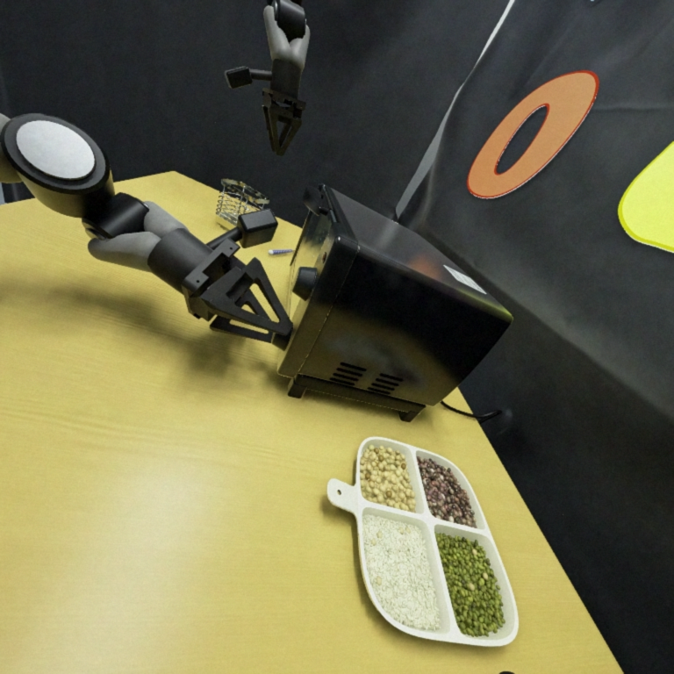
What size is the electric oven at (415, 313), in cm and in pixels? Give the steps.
Actual size ≈ 25.3 cm
Endpoints: (287, 286), (503, 332)
Size in the image = sqrt((503 - 287)^2 + (332 - 286)^2) = 221 px
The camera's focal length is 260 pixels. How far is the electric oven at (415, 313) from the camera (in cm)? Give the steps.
Depth = focal length * actual size / size in the image = 260 * 25.3 / 221 = 29.8 cm
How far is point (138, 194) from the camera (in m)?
0.594
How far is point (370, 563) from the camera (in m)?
0.219
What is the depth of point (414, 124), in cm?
100.8
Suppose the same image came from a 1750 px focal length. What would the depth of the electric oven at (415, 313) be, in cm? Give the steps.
Depth = focal length * actual size / size in the image = 1750 * 25.3 / 221 = 200.3 cm
